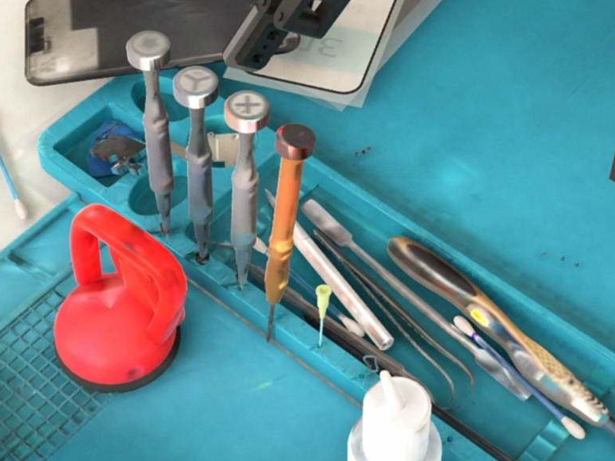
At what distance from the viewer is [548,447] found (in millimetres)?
584

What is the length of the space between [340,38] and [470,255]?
152 millimetres

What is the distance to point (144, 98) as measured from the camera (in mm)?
717

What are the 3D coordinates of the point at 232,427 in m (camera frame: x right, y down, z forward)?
(-0.034, 0.088, 0.595)

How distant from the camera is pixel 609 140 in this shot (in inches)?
27.25

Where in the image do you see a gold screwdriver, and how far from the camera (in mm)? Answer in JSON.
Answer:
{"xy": [296, 151], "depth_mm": 530}

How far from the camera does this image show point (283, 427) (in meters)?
0.595

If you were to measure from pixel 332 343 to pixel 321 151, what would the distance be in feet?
0.410

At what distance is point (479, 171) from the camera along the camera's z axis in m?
0.682

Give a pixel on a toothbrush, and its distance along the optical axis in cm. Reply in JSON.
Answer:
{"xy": [572, 388], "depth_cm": 58.8}

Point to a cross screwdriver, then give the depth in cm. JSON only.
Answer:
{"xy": [250, 116], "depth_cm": 53.2}

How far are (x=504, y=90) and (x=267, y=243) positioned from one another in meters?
0.160

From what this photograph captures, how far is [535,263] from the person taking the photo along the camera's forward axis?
0.646 meters

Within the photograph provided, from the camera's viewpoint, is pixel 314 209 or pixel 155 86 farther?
pixel 314 209

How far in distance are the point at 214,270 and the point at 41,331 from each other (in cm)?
8.6

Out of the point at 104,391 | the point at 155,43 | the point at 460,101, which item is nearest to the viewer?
the point at 155,43

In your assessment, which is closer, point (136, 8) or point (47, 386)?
point (47, 386)

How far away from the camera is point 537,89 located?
71.5 cm

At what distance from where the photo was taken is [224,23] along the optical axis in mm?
709

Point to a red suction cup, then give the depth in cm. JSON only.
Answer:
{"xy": [138, 328], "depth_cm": 60.0}

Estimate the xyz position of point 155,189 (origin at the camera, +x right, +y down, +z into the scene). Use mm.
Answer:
(-70, -19, 617)
